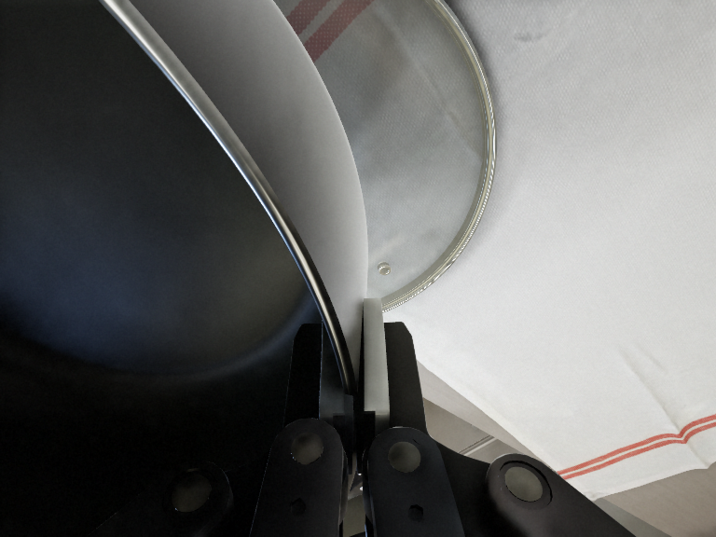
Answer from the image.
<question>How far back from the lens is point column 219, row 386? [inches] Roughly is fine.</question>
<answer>Around 9in.</answer>
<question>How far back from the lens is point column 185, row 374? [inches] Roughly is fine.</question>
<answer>Around 9in.</answer>
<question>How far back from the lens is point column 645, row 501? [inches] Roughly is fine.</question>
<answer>Around 20in.</answer>
